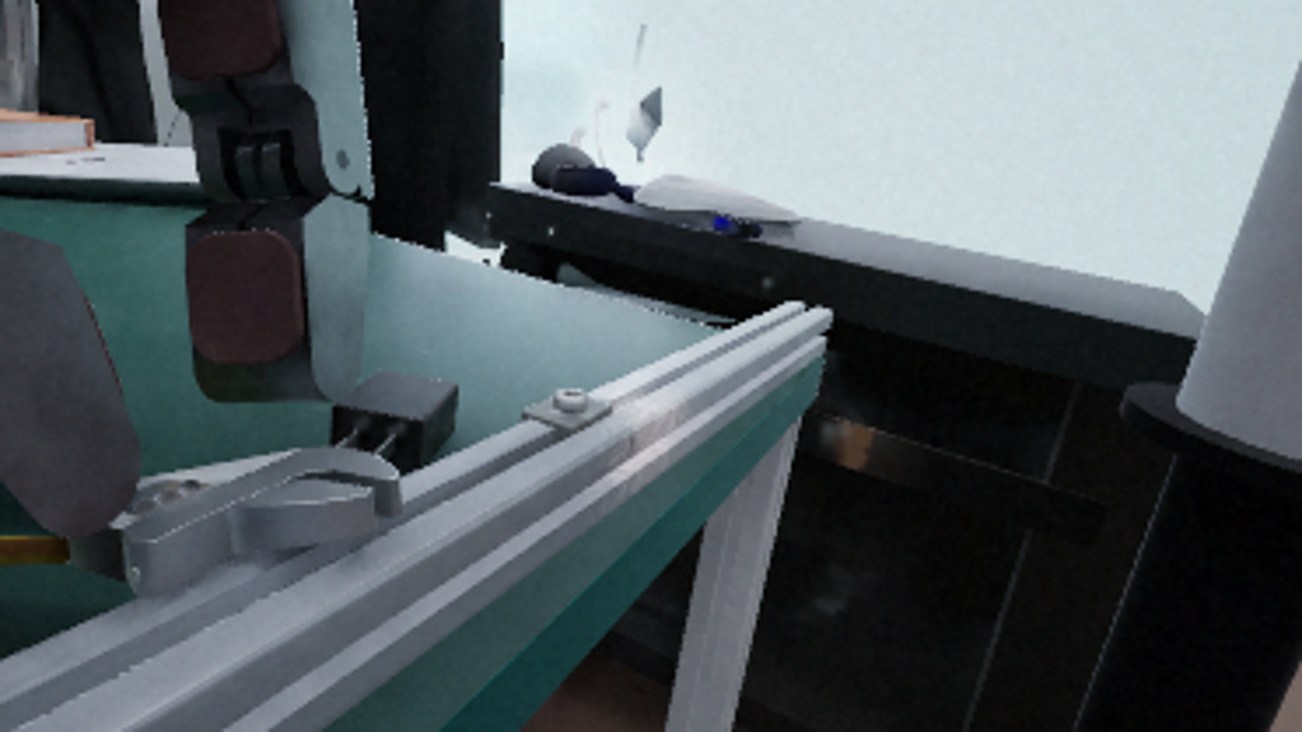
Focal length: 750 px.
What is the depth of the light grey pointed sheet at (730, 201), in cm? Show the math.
Actual size ≈ 21.2 cm
Edge pixels: (637, 191), (786, 207)
Size in pixels = √((786 − 637)² + (207 − 191)²) = 150 px
Depth = focal length × actual size / size in pixels = 750 × 21.2 / 150 = 106.0 cm
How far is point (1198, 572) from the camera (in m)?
0.481
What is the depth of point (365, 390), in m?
0.272
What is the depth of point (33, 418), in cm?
11.3
